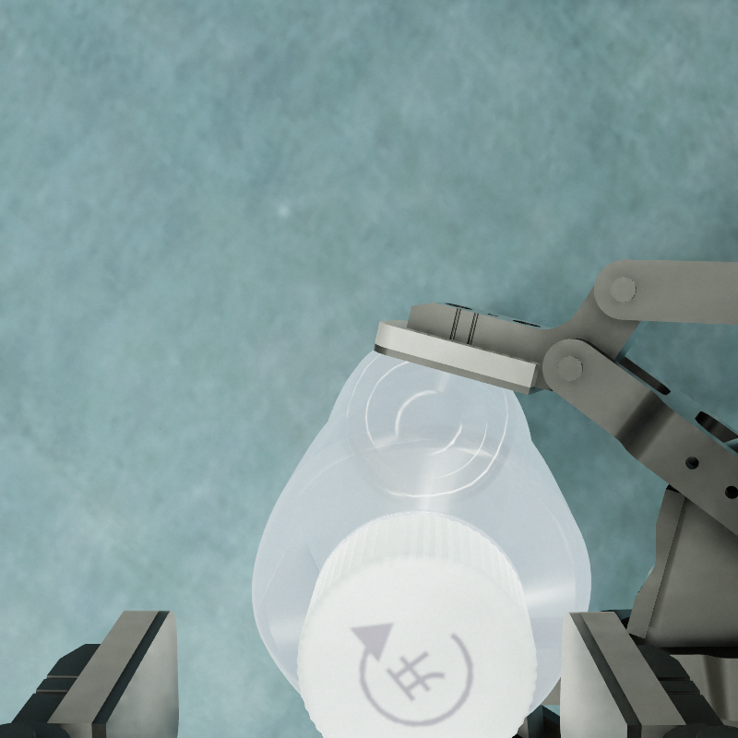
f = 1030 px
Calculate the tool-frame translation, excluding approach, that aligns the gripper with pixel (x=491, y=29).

3.3 cm right, 12.0 cm up

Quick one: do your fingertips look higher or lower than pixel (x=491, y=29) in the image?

lower

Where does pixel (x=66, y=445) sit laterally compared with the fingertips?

9.3 cm left

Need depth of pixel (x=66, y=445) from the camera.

~31.0 cm

